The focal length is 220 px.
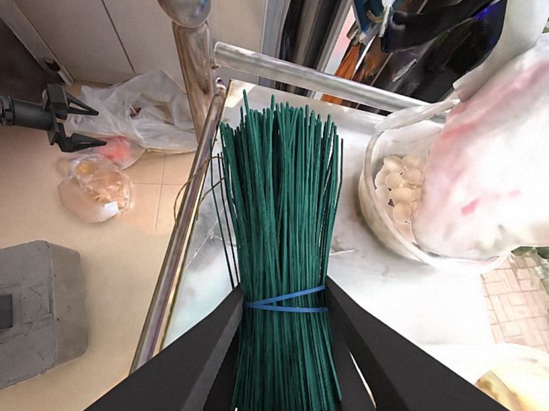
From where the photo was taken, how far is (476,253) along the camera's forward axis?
0.497 feet

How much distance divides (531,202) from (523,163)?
1.11 inches

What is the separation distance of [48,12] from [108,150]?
2.345 feet

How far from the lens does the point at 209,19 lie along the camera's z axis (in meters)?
1.237

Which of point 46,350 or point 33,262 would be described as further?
point 33,262

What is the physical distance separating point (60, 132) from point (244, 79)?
126.4 centimetres

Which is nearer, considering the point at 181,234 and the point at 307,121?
the point at 307,121

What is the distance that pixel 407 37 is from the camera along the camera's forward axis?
206 millimetres

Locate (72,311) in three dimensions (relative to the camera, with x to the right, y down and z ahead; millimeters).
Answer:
(-840, 453, 970)

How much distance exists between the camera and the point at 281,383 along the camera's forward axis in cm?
7.2

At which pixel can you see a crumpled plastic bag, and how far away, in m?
(541, 173), 0.106 m

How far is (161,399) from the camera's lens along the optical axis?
43 mm

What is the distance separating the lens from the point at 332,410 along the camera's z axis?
0.071 metres

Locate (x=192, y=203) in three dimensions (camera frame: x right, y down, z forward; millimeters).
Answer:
(-62, -1, 175)

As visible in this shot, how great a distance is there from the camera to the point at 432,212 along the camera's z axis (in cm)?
13.3

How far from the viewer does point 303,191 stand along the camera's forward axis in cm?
9.6

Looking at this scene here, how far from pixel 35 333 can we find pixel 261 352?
1232 millimetres

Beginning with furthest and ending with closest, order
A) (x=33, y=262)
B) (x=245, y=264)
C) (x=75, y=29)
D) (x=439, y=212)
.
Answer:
(x=75, y=29), (x=33, y=262), (x=439, y=212), (x=245, y=264)
